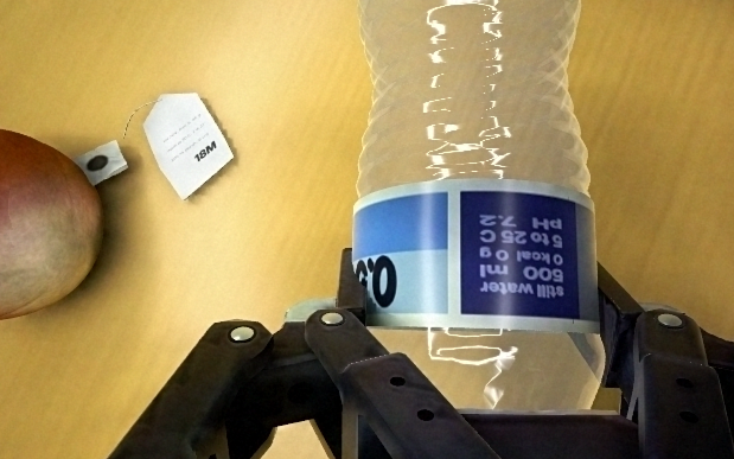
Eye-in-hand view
Prompt: How far is the spot at pixel (168, 285) from the spot at pixel (433, 199)? Measure in millimetres.
Response: 168 mm

Prompt: How far is the spot at pixel (19, 457) from the spot at pixel (355, 190)? Measure in millimetres.
Response: 195 mm

Prompt: How far is the spot at pixel (230, 57) from the spot at pixel (234, 344)? Measure in millimetres.
Response: 199 mm

Prompt: Depth comparison between the spot at pixel (353, 267) and the spot at pixel (355, 190): which is farther?
Response: the spot at pixel (355, 190)

Prompt: Let me know how far beyond the spot at pixel (234, 344) the spot at pixel (168, 285) sits along the viewing direction. Measure in millimetres.
Response: 144 mm

Prompt: Estimate how far from the lens the spot at pixel (19, 457) is. Measure in millimetres.
Response: 253 mm

Prompt: What's the camera depth reading for the spot at pixel (230, 57)? Measure in millimetres.
Response: 273 mm

Prompt: Distance of the spot at pixel (433, 199) from the lens? Measure in millimetres.
Response: 127 mm

